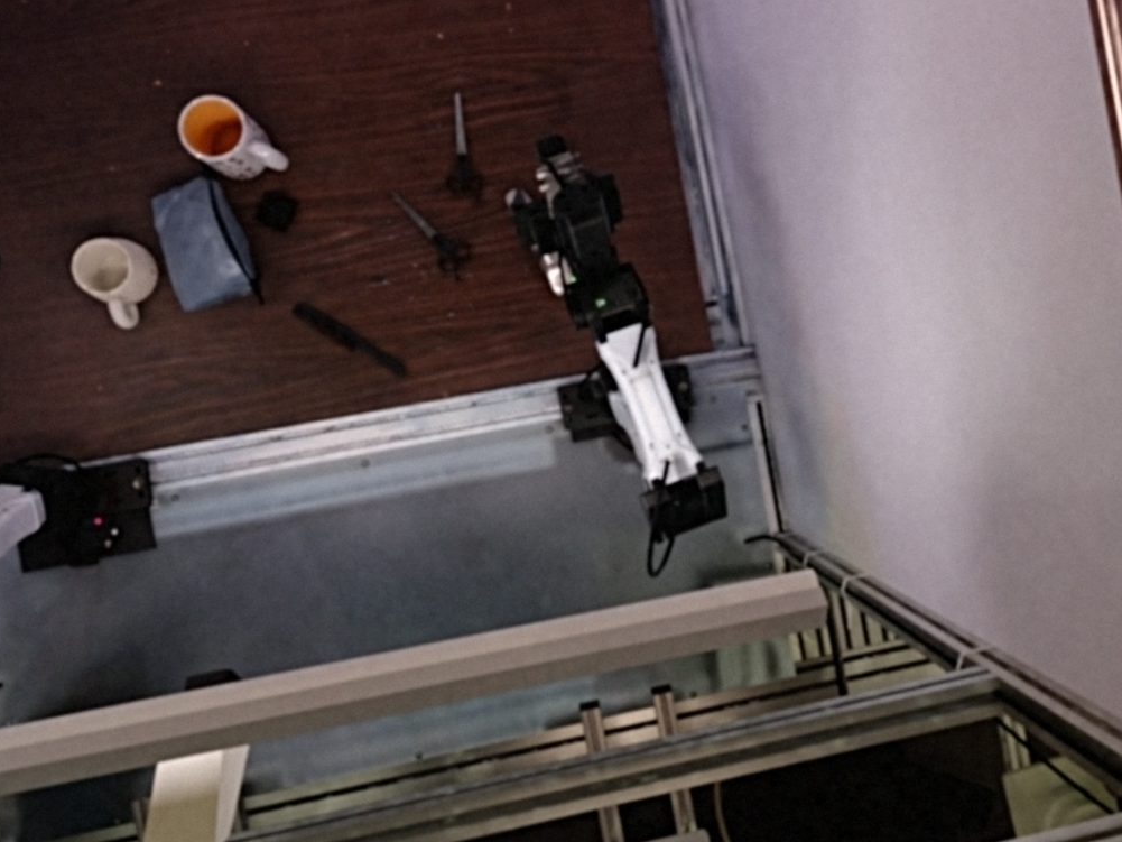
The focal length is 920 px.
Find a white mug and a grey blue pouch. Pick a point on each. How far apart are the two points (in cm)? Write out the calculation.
White mug: at (126, 269), depth ~ 133.4 cm
Grey blue pouch: at (220, 255), depth ~ 126.8 cm
Difference across the image ~ 16.9 cm
Depth difference = 133.4 - 126.8 = 6.6 cm
Distance = sqrt(difference across the image**2 + depth difference**2) = sqrt(16.9**2 + 6.6**2) = 18.1 cm
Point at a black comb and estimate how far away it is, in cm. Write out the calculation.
Position in the image: (399, 366)
Opposite edges: (295, 305), (403, 375)
Size in the image = sqrt((403 - 295)**2 + (375 - 305)**2) = 129 px
Actual size ~ 18.6 cm
Distance from the camera = focal length * actual size / size in the image = 920 * 18.6 / 129 = 132.7 cm
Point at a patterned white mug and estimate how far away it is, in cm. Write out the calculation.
Position in the image: (233, 137)
Opposite edges: (187, 105), (261, 171)
Size in the image = sqrt((261 - 187)**2 + (171 - 105)**2) = 99 px
Actual size ~ 13.3 cm
Distance from the camera = focal length * actual size / size in the image = 920 * 13.3 / 99 = 123.6 cm
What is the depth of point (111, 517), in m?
1.326
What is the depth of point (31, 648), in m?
1.316
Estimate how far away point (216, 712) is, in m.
0.610
